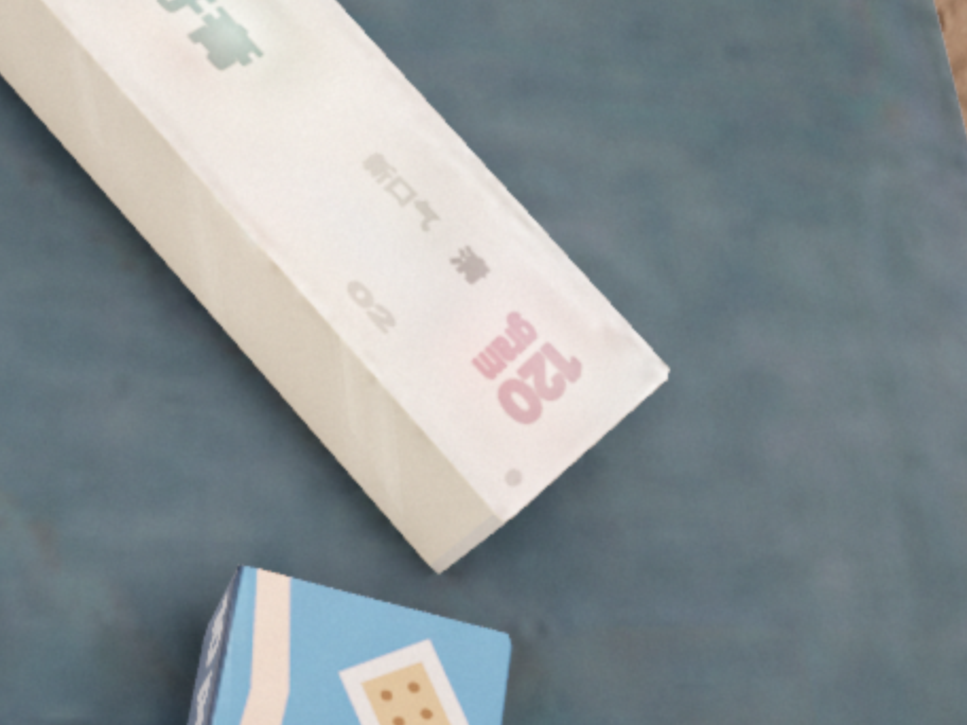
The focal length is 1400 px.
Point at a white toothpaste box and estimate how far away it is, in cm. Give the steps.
Pixel: (280, 204)
Edges: (159, 255), (383, 54)
Span in the image = sqrt((383 - 159)^2 + (255 - 54)^2) = 301 px
Actual span: about 6.9 cm
Distance from the camera = focal length * actual span / span in the image = 1400 * 6.9 / 301 = 32.1 cm
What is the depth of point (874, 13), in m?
0.424
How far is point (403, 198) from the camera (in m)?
0.307
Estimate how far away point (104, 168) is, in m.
0.326
